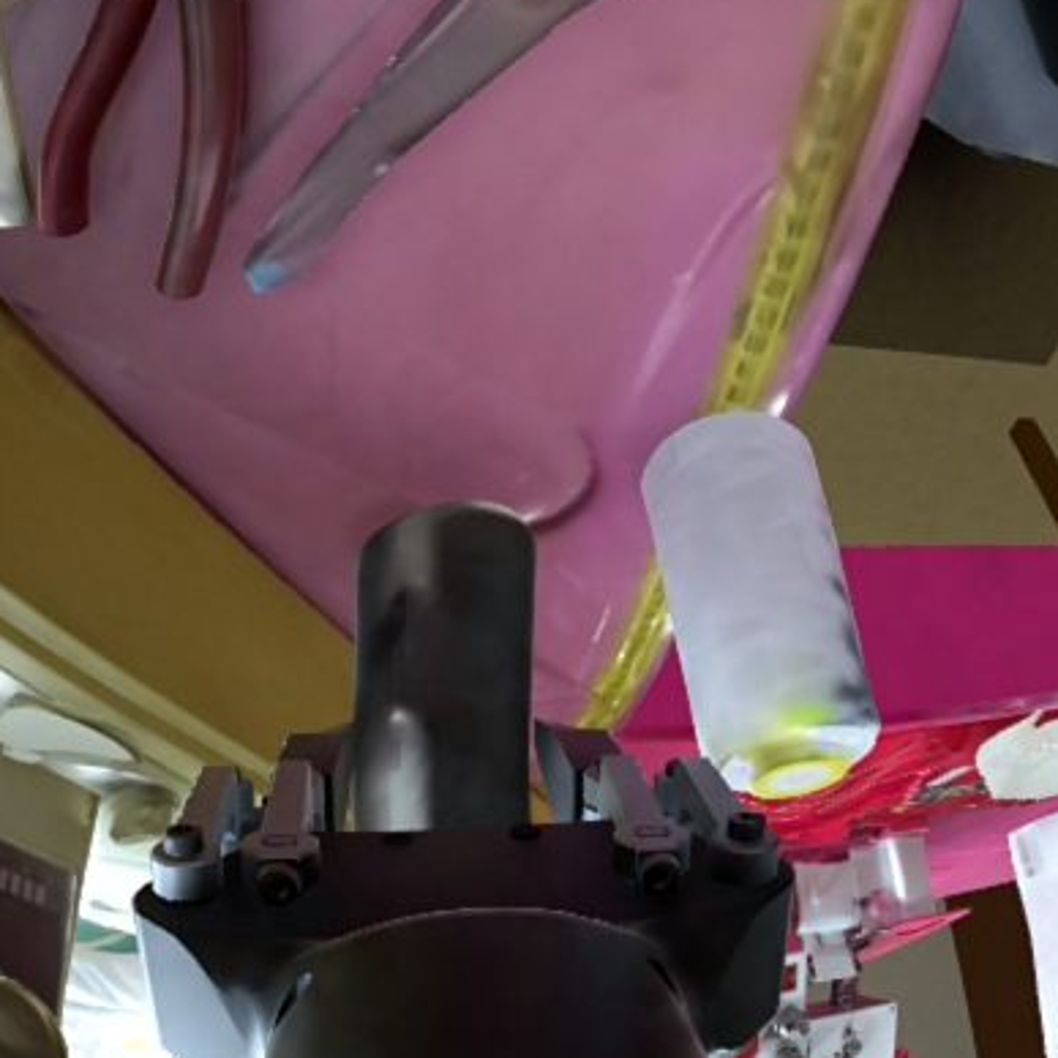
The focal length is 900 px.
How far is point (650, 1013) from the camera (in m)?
0.069
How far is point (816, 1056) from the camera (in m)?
0.504
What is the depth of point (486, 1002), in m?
0.066
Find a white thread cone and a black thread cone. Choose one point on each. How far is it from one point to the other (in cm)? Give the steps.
White thread cone: at (734, 609), depth ≈ 21.8 cm
Black thread cone: at (481, 614), depth ≈ 22.1 cm
Offset in the image plane ≈ 6.5 cm
Depth offset = 22.1 − 21.8 = 0.3 cm
Straight-line distance = √(offset in the image plane² + depth offset²) = √(6.5² + 0.3²) = 6.5 cm
